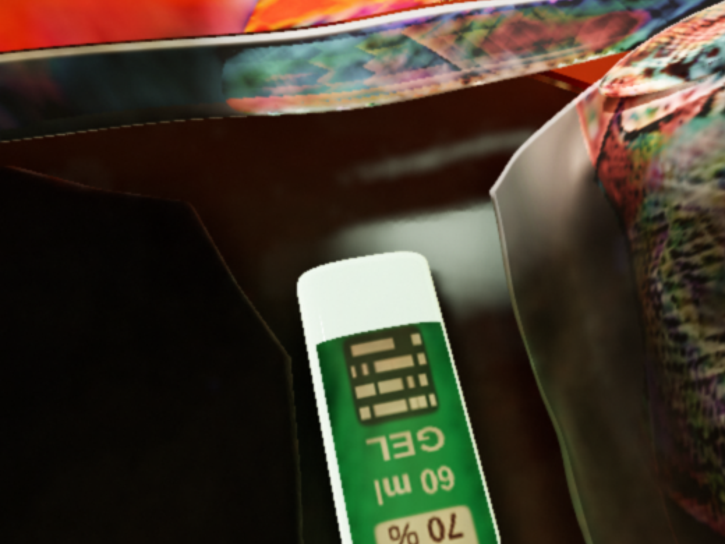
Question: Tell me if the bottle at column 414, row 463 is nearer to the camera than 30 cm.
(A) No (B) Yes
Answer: B

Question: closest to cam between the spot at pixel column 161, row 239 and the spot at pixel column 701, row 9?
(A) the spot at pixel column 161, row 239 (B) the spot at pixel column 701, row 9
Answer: B

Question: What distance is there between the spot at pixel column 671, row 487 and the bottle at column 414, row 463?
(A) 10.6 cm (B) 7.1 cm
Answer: B

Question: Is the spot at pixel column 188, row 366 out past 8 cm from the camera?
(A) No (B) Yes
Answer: B

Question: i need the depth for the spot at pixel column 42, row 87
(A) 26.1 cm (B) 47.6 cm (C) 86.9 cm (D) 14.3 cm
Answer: D

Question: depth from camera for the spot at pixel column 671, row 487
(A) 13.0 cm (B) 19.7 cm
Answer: A

